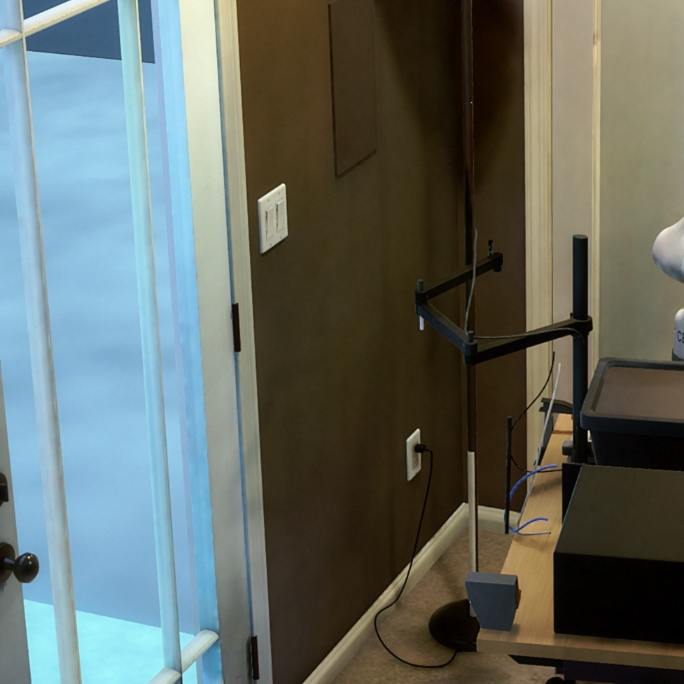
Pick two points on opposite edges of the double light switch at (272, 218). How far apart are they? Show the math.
Actual size ~ 11.5 cm
Opposite edges: (271, 191), (274, 245)
Size in pixels = sqrt((274 - 271)**2 + (245 - 191)**2) = 54 px
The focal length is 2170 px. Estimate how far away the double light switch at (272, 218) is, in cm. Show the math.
Distance from the camera = focal length * actual size / size in pixels = 2170 * 11.5 / 54 = 462.1 cm
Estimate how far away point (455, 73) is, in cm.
523.5
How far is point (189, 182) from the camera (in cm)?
407.0
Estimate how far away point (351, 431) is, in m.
4.910
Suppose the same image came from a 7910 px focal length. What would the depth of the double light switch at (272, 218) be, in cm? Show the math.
Distance from the camera = focal length * actual size / size in pixels = 7910 * 11.5 / 54 = 1684.5 cm
